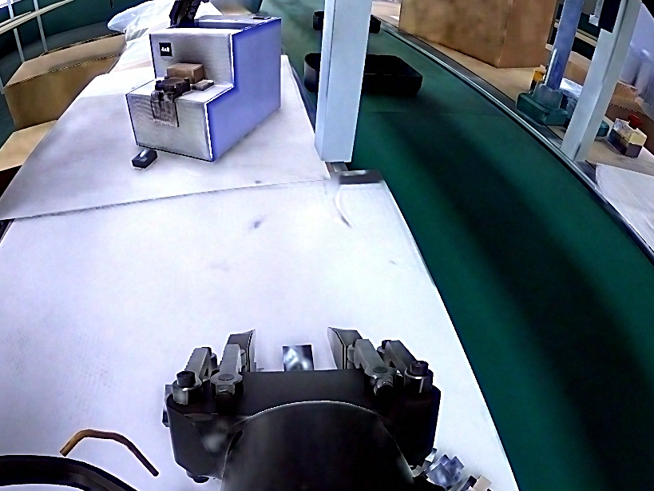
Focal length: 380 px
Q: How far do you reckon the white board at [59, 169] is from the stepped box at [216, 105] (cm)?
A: 23 centimeters
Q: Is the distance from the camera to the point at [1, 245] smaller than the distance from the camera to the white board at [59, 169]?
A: yes
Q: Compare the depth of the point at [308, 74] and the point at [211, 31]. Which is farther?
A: the point at [308, 74]
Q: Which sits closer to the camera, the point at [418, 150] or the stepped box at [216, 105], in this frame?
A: the stepped box at [216, 105]
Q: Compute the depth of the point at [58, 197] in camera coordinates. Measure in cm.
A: 35 centimeters
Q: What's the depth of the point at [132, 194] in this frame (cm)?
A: 36 centimeters
